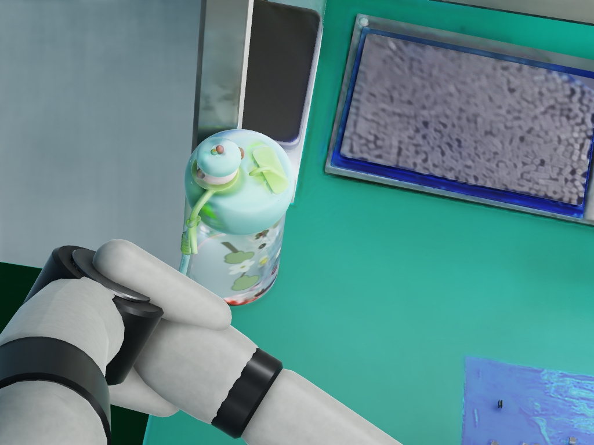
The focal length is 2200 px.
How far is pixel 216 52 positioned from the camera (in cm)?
175.3

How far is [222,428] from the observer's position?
1.540m

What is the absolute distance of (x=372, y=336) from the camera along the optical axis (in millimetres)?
1919

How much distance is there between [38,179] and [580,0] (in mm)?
803

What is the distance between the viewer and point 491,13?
83.64 inches

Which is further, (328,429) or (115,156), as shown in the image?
(115,156)

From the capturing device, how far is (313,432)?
152.1cm

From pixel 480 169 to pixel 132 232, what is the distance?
2.587 feet

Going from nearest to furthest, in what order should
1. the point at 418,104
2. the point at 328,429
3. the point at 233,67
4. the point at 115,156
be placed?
the point at 328,429 < the point at 233,67 < the point at 418,104 < the point at 115,156

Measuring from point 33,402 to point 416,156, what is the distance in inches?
32.57

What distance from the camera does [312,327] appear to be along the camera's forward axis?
1920 mm

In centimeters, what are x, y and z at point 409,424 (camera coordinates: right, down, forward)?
(9.6, 17.3, 187.6)

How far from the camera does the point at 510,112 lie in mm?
2047

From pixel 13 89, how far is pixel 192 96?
20.7 centimetres

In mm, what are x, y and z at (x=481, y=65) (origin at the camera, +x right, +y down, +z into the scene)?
(174, -148, 2074)

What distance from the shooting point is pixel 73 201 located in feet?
8.731

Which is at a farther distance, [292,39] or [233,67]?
[292,39]
